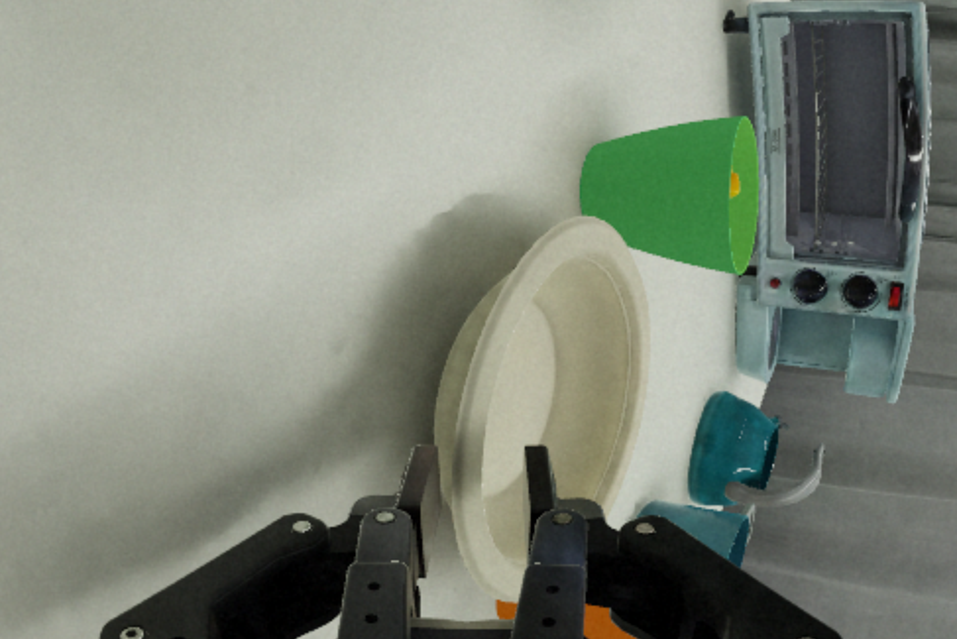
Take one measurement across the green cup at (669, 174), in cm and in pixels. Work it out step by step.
Actual size ≈ 6.5 cm
Endpoints: (669, 125), (669, 259)
Size in pixels = 259 − 125 = 134 px
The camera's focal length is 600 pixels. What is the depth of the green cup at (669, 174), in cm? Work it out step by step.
Distance = focal length × actual size / size in pixels = 600 × 6.5 / 134 = 29.1 cm
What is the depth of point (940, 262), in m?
1.31
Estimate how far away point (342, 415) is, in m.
0.18
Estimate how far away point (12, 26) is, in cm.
8.7
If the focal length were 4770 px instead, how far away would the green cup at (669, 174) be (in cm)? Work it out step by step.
Distance = focal length × actual size / size in pixels = 4770 × 6.5 / 134 = 231.4 cm
